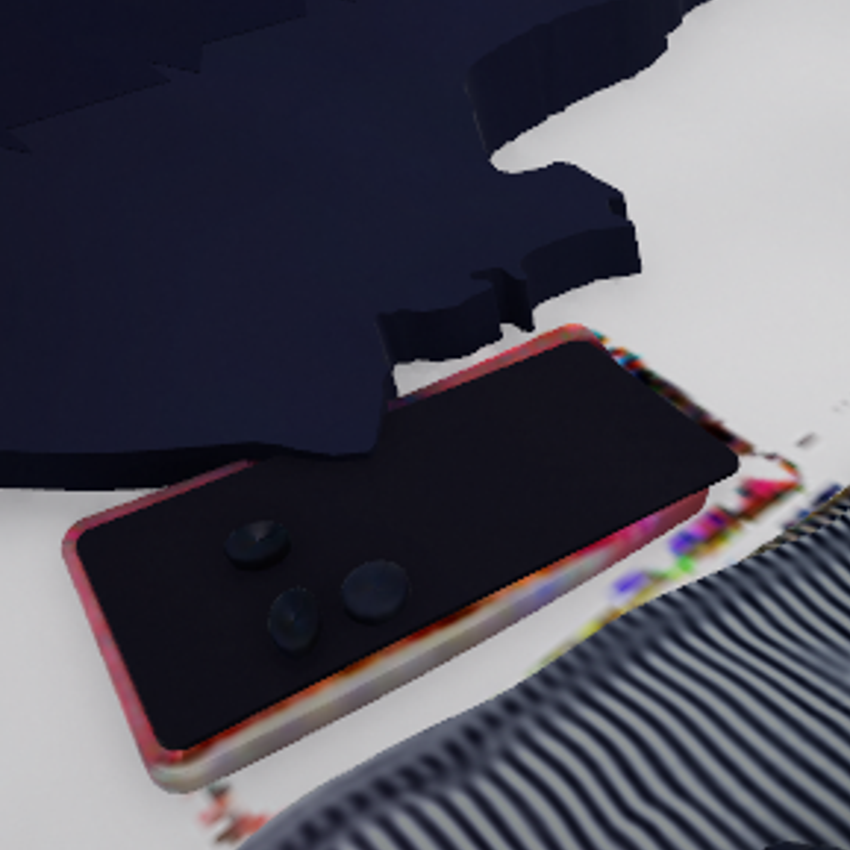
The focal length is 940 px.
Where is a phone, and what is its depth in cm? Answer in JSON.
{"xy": [507, 475], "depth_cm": 23.0}
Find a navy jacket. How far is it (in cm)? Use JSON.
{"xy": [136, 360], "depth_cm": 24.7}
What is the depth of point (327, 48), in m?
0.336
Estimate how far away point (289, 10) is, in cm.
34.2
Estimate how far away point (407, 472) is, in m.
0.231
